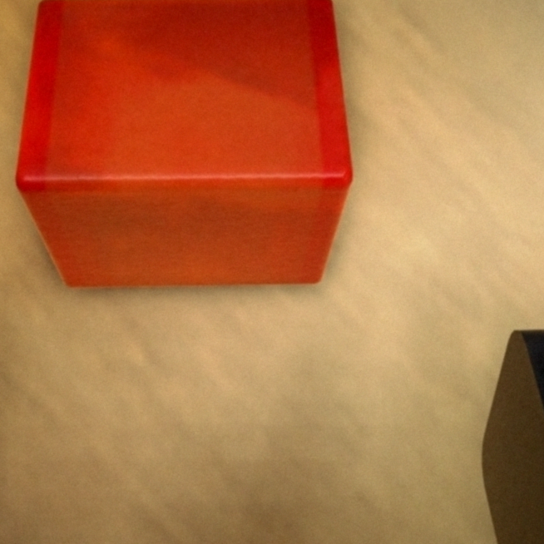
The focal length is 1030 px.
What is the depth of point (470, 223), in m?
0.154
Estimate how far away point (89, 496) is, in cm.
15.2
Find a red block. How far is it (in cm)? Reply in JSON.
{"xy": [216, 143], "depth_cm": 11.7}
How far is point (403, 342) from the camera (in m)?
0.153
